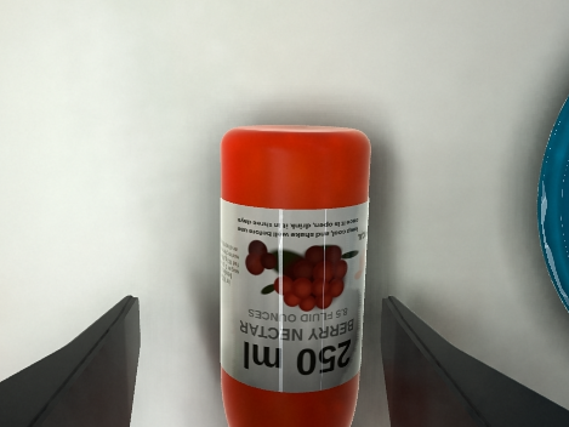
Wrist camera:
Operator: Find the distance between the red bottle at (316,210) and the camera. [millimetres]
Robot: Approx. 115 mm
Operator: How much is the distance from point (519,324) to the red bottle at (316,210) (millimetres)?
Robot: Approx. 67 mm
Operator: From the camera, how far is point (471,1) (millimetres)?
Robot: Approx. 135 mm
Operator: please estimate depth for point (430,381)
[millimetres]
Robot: Approx. 100 mm
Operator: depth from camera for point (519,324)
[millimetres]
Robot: Approx. 147 mm
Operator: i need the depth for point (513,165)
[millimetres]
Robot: Approx. 140 mm
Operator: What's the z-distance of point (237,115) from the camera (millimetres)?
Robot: Approx. 145 mm
